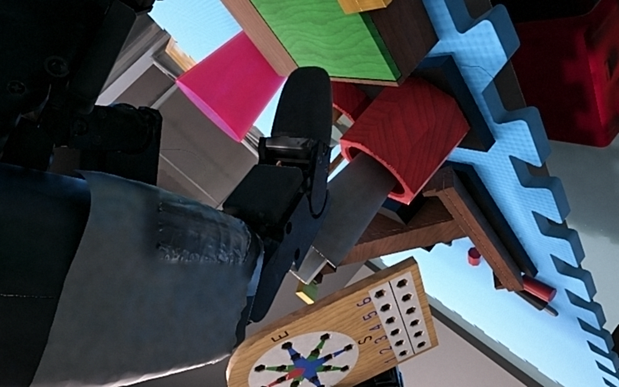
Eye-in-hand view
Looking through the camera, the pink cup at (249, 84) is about 29 cm away.
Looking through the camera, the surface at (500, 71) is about 19 cm away.
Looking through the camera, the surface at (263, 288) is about 10 cm away.
